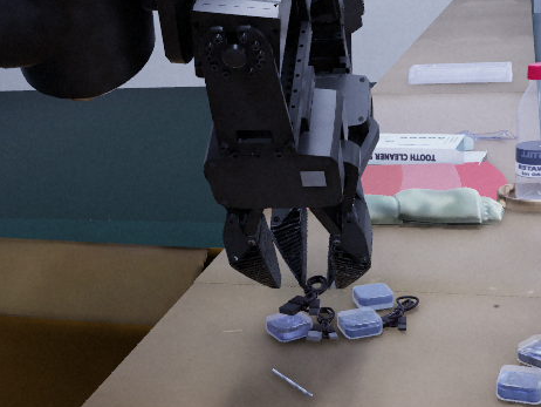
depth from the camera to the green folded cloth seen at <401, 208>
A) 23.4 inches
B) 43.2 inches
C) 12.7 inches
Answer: B)
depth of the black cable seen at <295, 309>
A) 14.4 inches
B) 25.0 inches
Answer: B)
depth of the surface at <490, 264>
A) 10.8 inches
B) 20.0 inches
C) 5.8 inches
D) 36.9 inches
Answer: D)
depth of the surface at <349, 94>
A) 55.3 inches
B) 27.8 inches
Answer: B)
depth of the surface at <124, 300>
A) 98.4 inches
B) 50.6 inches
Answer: B)
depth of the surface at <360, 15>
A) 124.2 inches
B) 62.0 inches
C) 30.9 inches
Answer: C)
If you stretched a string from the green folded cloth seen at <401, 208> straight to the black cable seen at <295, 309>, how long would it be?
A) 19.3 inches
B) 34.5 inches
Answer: A)
